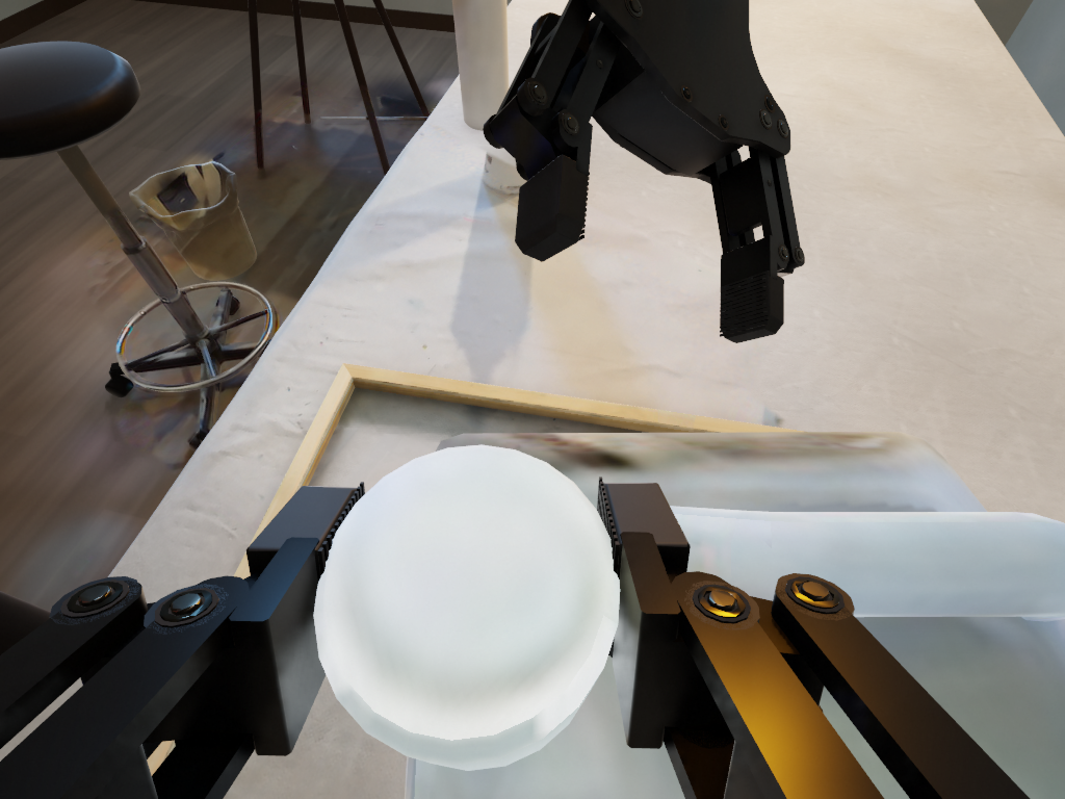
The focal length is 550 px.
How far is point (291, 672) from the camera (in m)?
0.060
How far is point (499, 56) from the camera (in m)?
0.610
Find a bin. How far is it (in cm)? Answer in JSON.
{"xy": [214, 226], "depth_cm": 166.7}
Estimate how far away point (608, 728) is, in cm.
11.3
